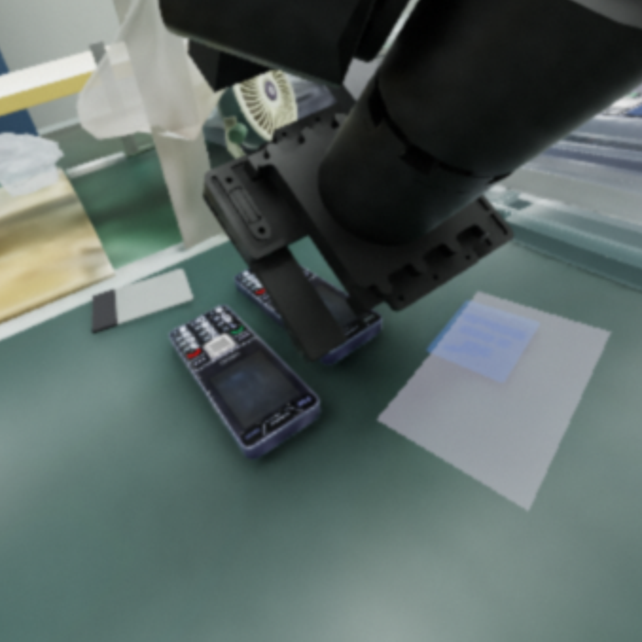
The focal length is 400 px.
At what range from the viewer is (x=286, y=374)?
0.821 feet

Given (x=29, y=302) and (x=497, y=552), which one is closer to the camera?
(x=497, y=552)

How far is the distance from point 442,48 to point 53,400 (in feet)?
0.97

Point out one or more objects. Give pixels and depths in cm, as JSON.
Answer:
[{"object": "flat cardboard sheet", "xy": [25, 235], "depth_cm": 43.1}, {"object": "film sheet", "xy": [548, 377], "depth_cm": 26.8}]

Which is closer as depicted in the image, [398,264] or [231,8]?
[231,8]

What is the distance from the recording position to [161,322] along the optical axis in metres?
0.31

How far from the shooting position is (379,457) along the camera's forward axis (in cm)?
23.3

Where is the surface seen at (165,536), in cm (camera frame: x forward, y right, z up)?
(19.9, -8.1, -10.5)

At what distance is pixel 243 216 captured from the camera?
178mm

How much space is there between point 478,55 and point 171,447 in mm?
229

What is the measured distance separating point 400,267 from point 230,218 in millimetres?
78

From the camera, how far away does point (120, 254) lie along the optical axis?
398 millimetres

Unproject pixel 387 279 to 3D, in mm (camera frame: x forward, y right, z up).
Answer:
(178, 23, 20)

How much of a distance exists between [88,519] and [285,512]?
104 mm

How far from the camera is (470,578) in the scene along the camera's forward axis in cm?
19.8

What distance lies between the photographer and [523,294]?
0.32 metres

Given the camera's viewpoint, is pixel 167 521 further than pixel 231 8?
Yes

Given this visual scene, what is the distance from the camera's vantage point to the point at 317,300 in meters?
0.19
